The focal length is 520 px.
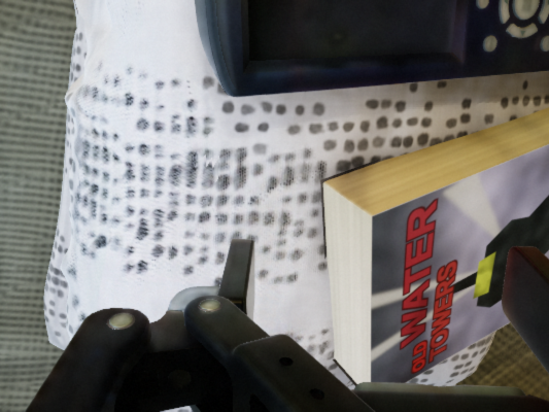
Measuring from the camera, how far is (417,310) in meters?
0.230

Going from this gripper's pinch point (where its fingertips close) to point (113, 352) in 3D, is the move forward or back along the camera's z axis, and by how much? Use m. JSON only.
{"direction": "back", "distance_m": 0.069}

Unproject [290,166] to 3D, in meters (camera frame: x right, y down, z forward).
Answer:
(0.007, -0.016, 0.215)

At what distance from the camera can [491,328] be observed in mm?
271

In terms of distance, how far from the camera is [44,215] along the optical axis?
364 mm

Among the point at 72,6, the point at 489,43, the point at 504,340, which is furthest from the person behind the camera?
the point at 504,340

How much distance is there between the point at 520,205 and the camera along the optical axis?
23.4cm

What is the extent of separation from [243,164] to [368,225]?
56mm

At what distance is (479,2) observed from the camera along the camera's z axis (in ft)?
0.644

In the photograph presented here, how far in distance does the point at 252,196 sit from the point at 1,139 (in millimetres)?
217

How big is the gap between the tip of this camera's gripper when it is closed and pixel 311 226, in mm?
63

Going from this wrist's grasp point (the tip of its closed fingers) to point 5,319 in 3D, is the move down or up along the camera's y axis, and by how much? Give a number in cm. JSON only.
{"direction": "down", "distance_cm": 6.6}

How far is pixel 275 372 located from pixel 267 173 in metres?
0.135

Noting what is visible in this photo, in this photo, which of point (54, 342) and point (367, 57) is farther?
point (54, 342)

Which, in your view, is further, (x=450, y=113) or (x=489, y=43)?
(x=450, y=113)

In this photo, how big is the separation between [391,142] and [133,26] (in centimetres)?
11.7

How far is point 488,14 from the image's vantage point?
0.660ft

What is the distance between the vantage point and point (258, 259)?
0.230m

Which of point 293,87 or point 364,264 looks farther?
point 364,264

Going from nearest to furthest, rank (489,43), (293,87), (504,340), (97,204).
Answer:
(293,87) < (489,43) < (97,204) < (504,340)

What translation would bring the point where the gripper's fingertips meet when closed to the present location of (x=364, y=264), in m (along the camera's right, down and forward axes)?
(0.003, 0.007, 0.040)

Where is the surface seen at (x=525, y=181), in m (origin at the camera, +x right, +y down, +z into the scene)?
(0.110, -0.011, 0.228)

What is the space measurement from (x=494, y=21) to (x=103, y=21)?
17.0cm

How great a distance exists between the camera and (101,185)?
0.227 metres

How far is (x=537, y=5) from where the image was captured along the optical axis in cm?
20.7

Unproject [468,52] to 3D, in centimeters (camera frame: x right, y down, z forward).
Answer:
(7.6, -6.0, 20.3)

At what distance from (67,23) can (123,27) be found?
0.505 feet
